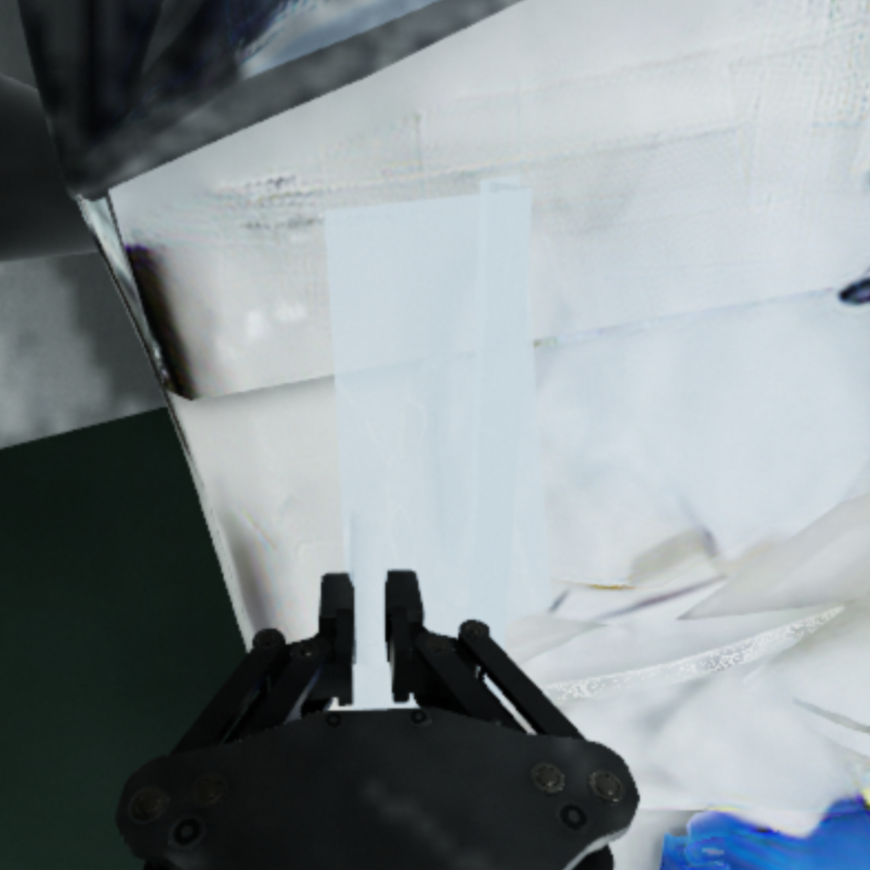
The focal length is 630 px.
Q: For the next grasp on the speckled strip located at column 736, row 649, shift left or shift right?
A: Right.
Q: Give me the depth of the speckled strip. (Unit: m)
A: 0.321 metres.
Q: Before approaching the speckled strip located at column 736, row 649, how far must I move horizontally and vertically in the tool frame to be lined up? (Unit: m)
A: Right: 0.190 metres and down: 0.125 metres.
